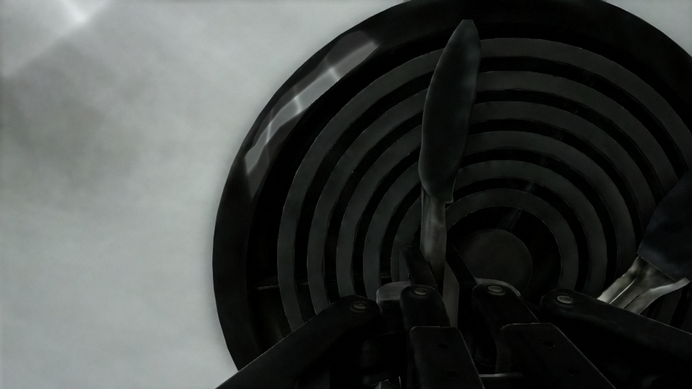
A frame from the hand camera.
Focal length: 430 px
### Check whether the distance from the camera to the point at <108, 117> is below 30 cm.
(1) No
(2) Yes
2

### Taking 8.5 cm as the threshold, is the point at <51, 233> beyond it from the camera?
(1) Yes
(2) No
1

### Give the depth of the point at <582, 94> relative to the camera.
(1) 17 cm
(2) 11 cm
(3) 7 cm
1

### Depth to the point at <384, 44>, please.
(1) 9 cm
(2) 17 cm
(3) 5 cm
2

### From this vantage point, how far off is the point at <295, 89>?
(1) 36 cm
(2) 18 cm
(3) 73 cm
2

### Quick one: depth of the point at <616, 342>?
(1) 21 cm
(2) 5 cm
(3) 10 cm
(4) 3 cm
3

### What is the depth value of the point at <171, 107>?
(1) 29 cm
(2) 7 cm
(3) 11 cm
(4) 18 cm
4

